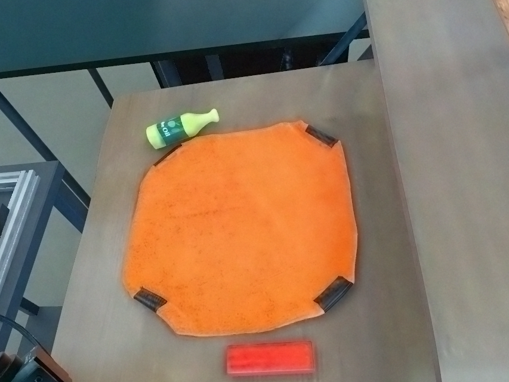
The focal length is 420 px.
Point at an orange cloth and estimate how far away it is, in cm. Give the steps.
Pixel: (210, 269)
Endpoints: (127, 251), (353, 214)
Apparent span = sqrt((353 - 127)^2 + (251 - 214)^2) = 229 px
Physical span ≈ 28.1 cm
Depth = focal length * physical span / apparent span = 420 * 28.1 / 229 = 51.5 cm
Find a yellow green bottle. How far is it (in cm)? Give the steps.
Pixel: (180, 131)
Endpoints: (148, 139), (218, 114)
Apparent span = sqrt((218 - 148)^2 + (139 - 114)^2) = 74 px
Physical span ≈ 10.4 cm
Depth = focal length * physical span / apparent span = 420 * 10.4 / 74 = 59.0 cm
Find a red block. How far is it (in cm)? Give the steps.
Pixel: (243, 360)
Endpoints: (226, 360), (313, 356)
Apparent span = sqrt((313 - 226)^2 + (360 - 356)^2) = 87 px
Physical span ≈ 8.7 cm
Depth = focal length * physical span / apparent span = 420 * 8.7 / 87 = 42.0 cm
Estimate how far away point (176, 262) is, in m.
0.510
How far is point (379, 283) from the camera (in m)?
0.443
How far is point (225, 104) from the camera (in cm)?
62.8
